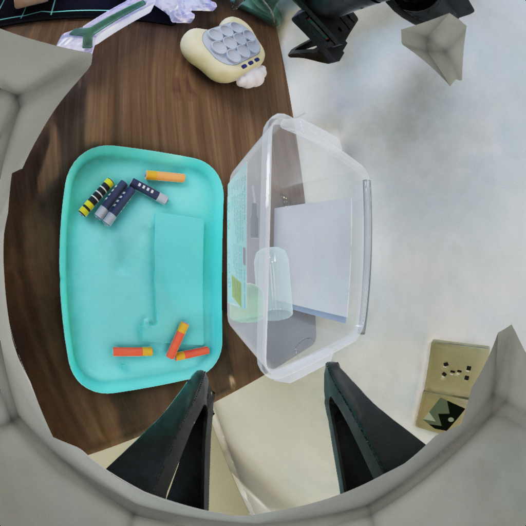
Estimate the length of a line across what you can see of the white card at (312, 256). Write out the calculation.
Real size ≈ 14.4 cm
Endpoints: (312, 202), (312, 314)
Size in pixels = 314 − 202 = 112 px
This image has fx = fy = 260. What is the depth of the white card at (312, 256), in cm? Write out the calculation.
Distance = focal length × real size / size in pixels = 260 × 14.4 / 112 = 33.4 cm
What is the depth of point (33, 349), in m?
0.166
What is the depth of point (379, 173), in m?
0.305
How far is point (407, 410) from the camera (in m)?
0.330
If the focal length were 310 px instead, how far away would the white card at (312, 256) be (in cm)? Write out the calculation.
Distance = focal length × real size / size in pixels = 310 × 14.4 / 112 = 39.9 cm
